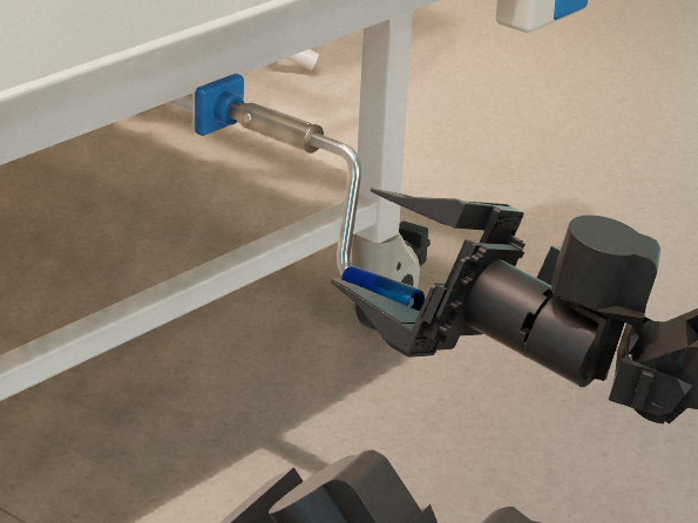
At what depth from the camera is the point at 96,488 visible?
68.18 inches

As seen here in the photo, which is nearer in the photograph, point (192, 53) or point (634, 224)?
point (192, 53)

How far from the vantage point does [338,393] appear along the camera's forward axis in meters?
1.91

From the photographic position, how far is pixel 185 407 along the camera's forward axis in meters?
1.87

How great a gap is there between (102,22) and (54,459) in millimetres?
608

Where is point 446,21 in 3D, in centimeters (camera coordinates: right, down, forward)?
(16.3, -40.2, 296.7)

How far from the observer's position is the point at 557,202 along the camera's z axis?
2.36 meters

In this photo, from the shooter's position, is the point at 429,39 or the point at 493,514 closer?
the point at 493,514

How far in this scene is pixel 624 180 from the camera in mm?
2430

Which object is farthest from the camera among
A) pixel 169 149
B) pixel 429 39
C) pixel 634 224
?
pixel 429 39

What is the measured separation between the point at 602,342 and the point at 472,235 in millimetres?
961

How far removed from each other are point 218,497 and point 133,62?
49.0cm

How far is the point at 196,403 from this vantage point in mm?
1876

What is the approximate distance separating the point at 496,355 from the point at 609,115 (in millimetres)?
751

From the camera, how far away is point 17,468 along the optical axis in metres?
1.76

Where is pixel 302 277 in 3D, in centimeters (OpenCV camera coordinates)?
(-5.7, 1.9, 213.9)

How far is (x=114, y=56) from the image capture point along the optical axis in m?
1.33
